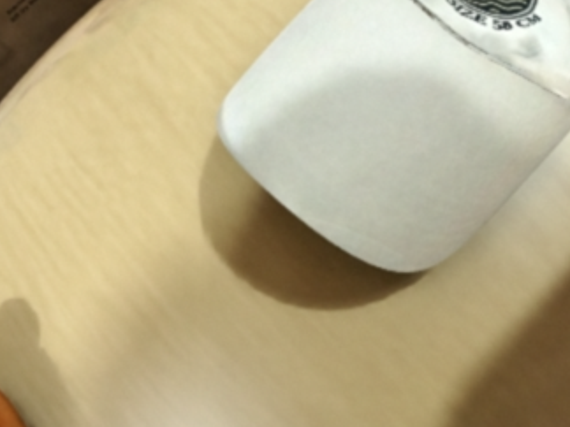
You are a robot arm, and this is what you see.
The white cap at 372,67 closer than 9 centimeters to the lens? Nope
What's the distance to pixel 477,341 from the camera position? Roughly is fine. The camera is 16 centimeters from pixel 477,341.
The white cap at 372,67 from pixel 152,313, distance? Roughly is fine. Looks like 13 centimeters.
